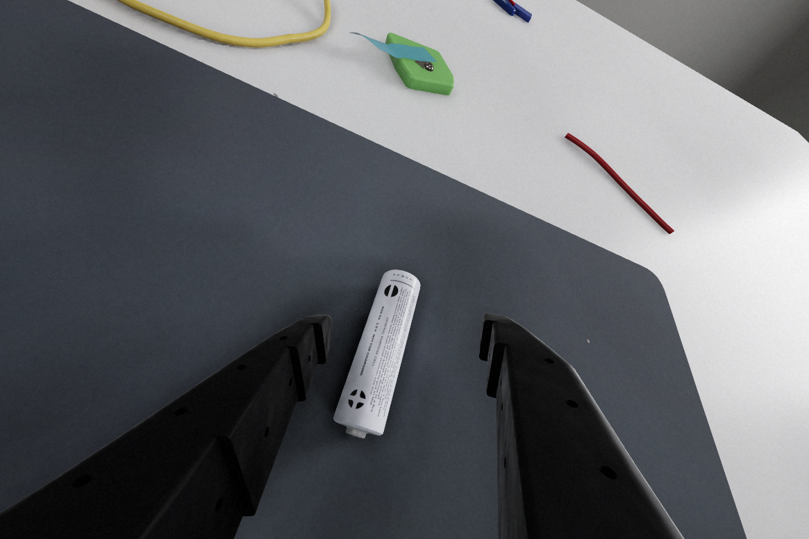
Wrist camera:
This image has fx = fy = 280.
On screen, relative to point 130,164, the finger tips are lower.
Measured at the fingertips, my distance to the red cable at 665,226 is 23.6cm.
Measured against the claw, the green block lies right.
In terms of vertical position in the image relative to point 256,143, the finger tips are further down.
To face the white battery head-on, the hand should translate 0.3cm left and 0.6cm down.
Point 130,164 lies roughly 10.7cm from the fingertips.
